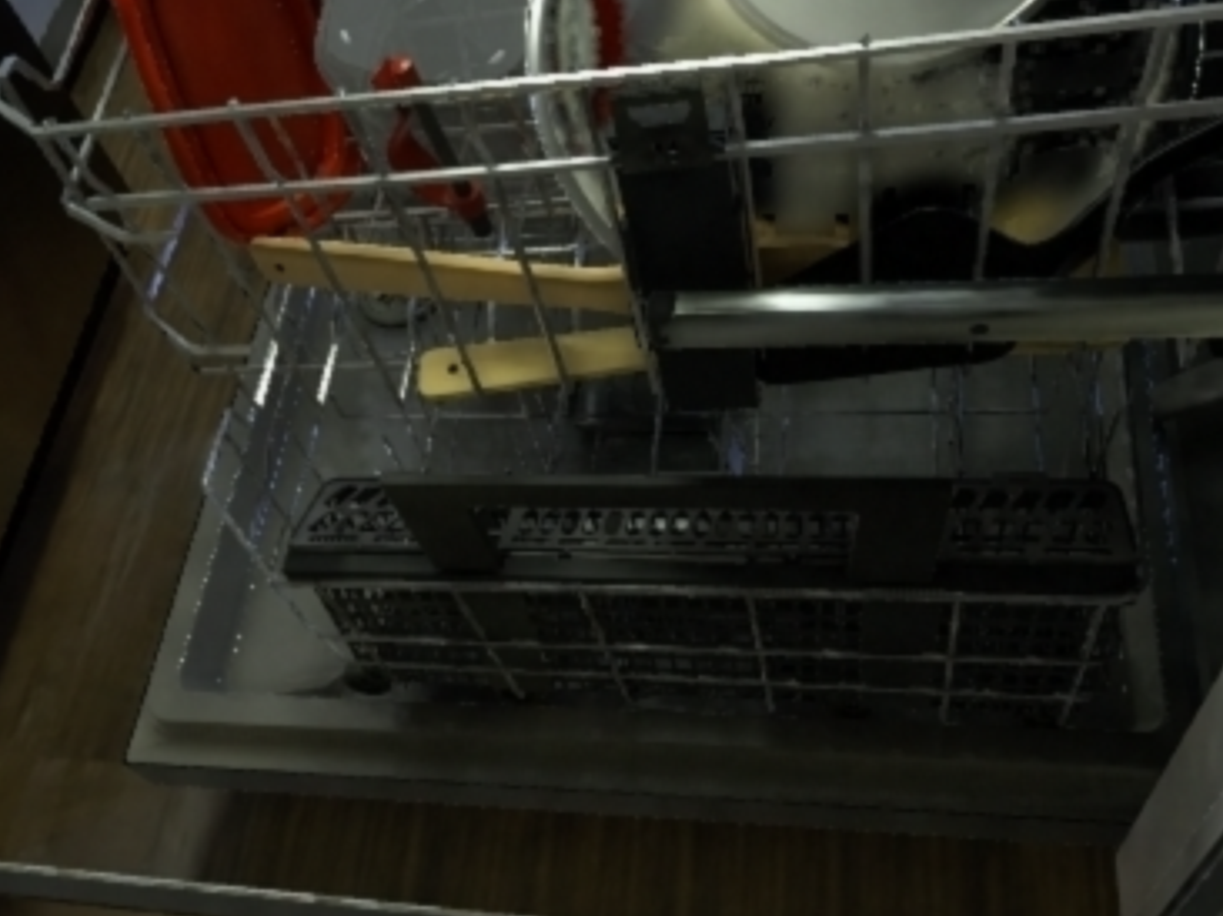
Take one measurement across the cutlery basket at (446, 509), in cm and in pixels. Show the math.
True size ~ 44.8 cm
Edges: (301, 516), (1135, 539)
Size in the image = sqrt((1135 - 301)**2 + (539 - 516)**2) = 834 px
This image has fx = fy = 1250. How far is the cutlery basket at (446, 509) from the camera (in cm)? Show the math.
Depth = focal length * true size / size in the image = 1250 * 44.8 / 834 = 67.1 cm
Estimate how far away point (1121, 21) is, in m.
0.352
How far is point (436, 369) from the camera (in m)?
0.585
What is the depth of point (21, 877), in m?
1.031
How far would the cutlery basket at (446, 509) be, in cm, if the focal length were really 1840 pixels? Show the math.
Depth = focal length * true size / size in the image = 1840 * 44.8 / 834 = 98.8 cm
